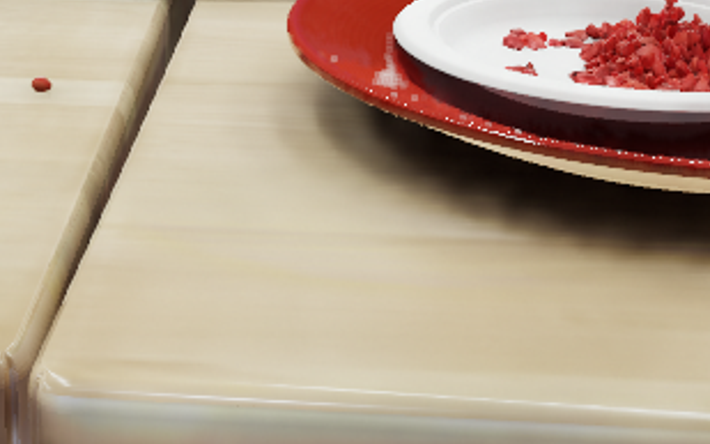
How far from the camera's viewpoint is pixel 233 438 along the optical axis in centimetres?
35.3

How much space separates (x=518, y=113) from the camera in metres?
0.525

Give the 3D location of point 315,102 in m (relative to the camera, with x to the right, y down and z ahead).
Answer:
(-0.012, -0.038, 0.540)

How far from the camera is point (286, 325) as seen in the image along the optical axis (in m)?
0.383

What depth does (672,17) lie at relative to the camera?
0.564 meters

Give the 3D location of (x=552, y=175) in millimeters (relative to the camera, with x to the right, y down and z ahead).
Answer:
(57, -13, 484)

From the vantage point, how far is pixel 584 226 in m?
0.448

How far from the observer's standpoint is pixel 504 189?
472 millimetres

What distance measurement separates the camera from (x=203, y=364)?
36.2cm

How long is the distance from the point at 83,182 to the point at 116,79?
9.7 centimetres

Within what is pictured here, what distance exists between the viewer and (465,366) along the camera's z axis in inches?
14.41

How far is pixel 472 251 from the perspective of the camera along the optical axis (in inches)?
16.85

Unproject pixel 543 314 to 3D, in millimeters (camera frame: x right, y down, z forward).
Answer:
(45, 22, 394)
